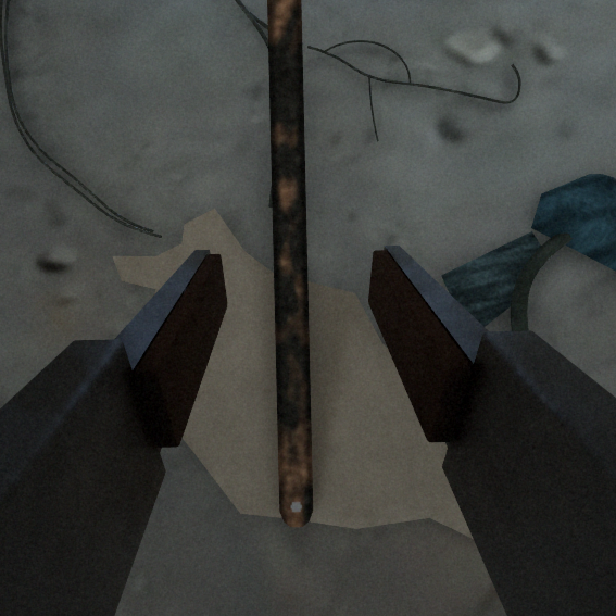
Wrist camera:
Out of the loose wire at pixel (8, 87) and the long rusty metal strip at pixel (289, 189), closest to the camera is the long rusty metal strip.
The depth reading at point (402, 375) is 63 millimeters.
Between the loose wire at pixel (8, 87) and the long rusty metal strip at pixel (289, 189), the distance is 141 millimeters.
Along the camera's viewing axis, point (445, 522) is 120 millimeters out.
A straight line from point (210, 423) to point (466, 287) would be 111 millimeters long.
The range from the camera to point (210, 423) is 123 millimeters.
